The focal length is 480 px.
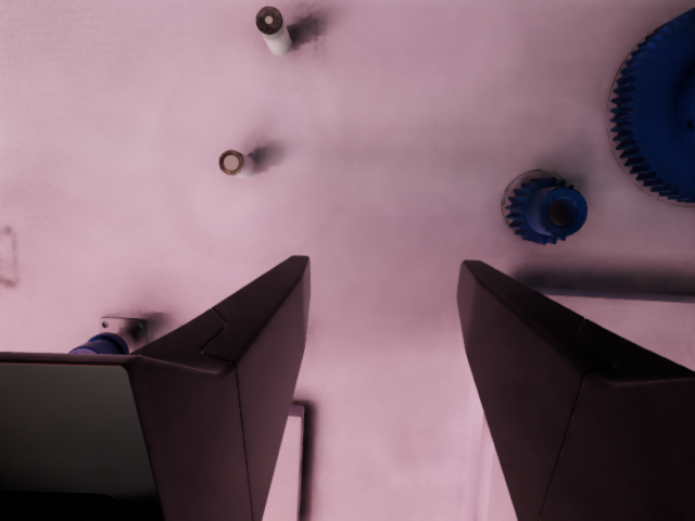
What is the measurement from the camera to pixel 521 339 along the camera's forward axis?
7.7 cm

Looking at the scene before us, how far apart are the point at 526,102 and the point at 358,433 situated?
13.0 cm

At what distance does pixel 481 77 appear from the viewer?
16.0 cm

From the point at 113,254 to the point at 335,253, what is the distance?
78 millimetres

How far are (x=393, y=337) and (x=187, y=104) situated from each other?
4.21 inches

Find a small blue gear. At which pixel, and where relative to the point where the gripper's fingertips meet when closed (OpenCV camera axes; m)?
(529, 223), offset (0.050, -0.016, 0.042)

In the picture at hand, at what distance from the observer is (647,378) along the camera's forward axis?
5.9cm

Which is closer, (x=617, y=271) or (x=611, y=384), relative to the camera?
(x=611, y=384)

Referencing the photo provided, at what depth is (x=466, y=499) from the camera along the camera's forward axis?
0.18 metres

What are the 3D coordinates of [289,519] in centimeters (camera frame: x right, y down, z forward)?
(-2.1, 9.2, 17.2)

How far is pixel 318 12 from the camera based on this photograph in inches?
6.24

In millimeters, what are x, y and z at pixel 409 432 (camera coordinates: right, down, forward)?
(23, 63, 176)

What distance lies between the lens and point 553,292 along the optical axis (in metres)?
0.16

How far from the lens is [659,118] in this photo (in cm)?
15.1

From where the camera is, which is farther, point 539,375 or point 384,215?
point 384,215

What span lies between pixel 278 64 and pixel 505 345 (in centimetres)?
12.2

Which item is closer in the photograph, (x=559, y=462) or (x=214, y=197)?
(x=559, y=462)

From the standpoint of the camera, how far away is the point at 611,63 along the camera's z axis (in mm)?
159
